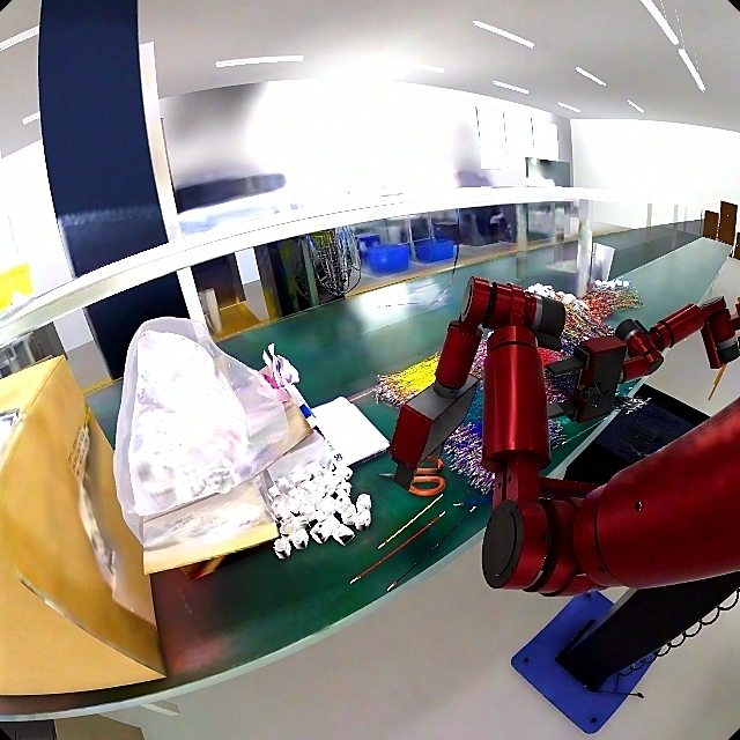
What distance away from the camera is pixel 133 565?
426 mm

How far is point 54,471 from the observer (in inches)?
12.65

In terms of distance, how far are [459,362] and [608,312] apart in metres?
1.10

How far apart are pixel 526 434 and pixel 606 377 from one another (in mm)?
386

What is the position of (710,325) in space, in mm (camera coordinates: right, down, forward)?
(783, -102, 544)

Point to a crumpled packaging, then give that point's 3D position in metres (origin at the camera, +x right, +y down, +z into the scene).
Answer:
(282, 394), at (-0.139, 0.040, 0.552)

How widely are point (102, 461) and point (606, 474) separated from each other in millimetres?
1426

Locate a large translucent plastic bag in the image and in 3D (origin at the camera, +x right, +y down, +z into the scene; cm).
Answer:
(169, 467), at (-25.2, 12.3, 38.6)

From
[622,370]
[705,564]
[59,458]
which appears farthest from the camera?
[622,370]

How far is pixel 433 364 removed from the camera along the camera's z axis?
944 millimetres

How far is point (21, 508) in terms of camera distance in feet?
0.73

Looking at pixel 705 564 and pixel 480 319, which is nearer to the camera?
pixel 705 564

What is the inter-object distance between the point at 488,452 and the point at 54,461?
52.5 cm

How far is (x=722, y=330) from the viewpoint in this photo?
0.52 meters

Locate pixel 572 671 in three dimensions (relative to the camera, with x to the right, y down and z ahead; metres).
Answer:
(0.638, 0.946, 0.696)

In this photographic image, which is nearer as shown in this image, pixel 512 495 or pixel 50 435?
pixel 512 495

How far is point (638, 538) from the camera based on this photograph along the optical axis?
134mm

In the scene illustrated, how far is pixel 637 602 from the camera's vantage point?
18.82 inches

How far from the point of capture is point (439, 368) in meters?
0.44
